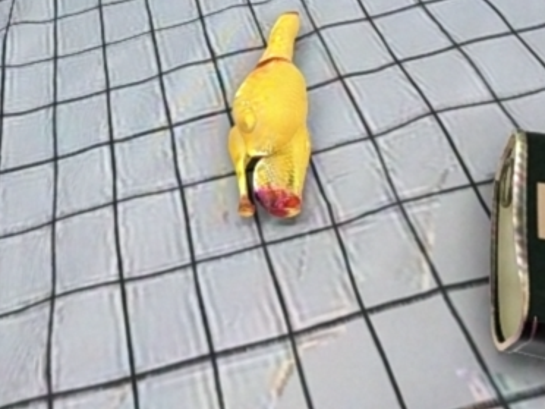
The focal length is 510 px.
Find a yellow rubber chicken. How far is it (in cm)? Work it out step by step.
Location: (280, 167)
Opposite edges: (232, 114), (305, 114)
Apparent span = 305 - 232 = 73 px
Physical span ≈ 4.1 cm
Distance = focal length × physical span / apparent span = 510 × 4.1 / 73 = 28.6 cm
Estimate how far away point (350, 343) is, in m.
0.225
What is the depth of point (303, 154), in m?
0.277
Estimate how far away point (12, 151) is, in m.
0.331
